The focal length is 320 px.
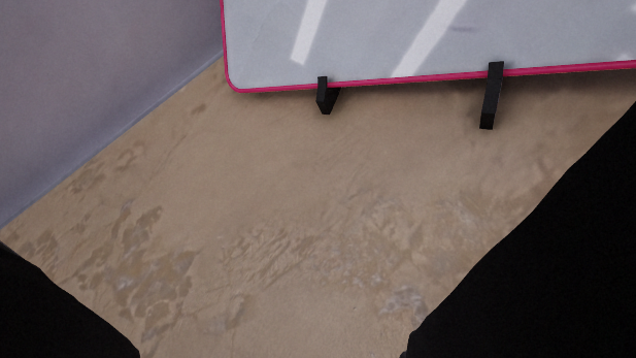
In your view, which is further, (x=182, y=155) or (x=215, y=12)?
(x=215, y=12)

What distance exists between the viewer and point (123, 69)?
0.455 m

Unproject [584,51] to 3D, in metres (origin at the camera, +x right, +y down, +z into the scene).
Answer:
(0.186, -0.090, 0.243)

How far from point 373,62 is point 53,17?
400 millimetres

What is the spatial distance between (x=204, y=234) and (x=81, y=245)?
0.187 meters

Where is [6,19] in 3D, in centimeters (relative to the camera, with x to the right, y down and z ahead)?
(-37.3, -19.1, 34.9)

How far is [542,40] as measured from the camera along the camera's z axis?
252mm

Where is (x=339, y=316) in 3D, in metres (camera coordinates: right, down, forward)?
(0.015, 0.105, 0.253)

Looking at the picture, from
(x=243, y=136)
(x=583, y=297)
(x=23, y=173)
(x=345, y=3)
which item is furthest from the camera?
(x=23, y=173)

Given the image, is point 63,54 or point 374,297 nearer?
point 374,297

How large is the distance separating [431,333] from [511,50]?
10.54 inches

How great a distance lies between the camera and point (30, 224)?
1.441ft

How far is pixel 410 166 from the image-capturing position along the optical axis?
29.5cm

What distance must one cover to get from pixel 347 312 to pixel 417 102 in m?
0.205

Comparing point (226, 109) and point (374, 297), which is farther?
point (226, 109)

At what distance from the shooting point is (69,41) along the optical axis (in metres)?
0.397

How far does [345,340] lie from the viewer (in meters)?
0.244

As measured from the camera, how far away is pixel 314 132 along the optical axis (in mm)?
349

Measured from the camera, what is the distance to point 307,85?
348 mm

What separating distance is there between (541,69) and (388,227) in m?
0.164

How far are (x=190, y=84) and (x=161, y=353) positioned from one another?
1.188ft

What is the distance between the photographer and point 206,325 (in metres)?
0.282

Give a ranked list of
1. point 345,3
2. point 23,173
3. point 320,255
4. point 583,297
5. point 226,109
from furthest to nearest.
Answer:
point 23,173
point 226,109
point 345,3
point 320,255
point 583,297
